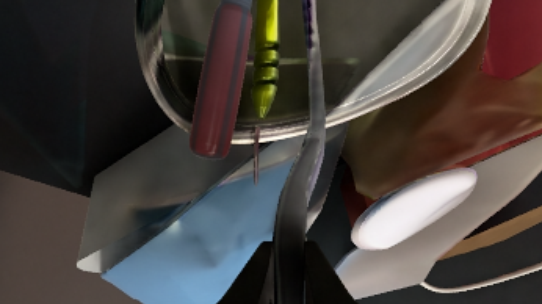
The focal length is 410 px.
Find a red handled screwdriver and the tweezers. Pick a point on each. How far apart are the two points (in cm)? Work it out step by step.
Red handled screwdriver: at (215, 123), depth ≈ 12.7 cm
Tweezers: at (296, 212), depth ≈ 11.6 cm
Difference across the image ≈ 3.6 cm
Depth difference = 12.7 - 11.6 = 1.1 cm
Straight-line distance = sqrt(difference across the image^2 + depth difference^2) = sqrt(3.6^2 + 1.1^2) = 3.8 cm
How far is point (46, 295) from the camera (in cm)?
73.6
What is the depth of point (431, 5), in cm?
13.8
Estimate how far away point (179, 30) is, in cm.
14.8
